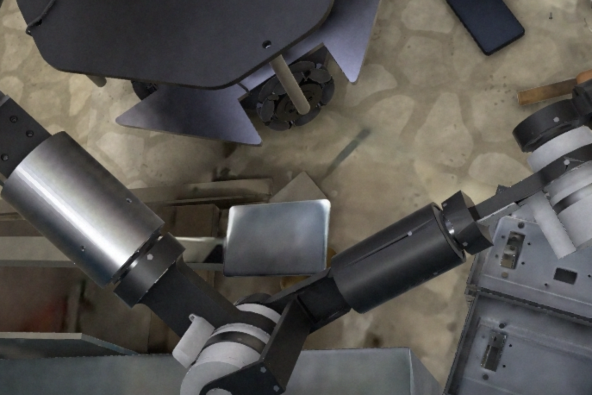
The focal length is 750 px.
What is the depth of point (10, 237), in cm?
111.8
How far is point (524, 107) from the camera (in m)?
1.186
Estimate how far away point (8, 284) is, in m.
1.386
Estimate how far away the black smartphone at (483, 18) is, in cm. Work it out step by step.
True size: about 7.5 cm
Opposite edges: (467, 30), (505, 3)
Size in pixels = sqrt((505 - 467)^2 + (30 - 3)^2) = 47 px
Depth = focal length * true size / size in pixels = 750 * 7.5 / 47 = 119.7 cm
